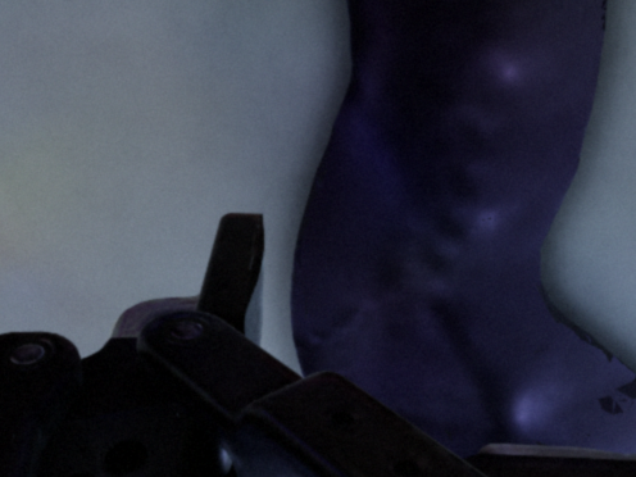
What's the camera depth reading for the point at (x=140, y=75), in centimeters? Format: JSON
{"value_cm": 25.5}
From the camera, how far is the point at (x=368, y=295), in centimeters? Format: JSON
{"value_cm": 26.1}
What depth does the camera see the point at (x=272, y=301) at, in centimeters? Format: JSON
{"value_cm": 28.7}
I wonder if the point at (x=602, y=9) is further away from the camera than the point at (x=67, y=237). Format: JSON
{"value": false}
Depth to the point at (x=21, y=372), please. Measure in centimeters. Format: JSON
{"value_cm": 10.3}
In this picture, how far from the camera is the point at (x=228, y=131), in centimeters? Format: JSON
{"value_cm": 26.2}
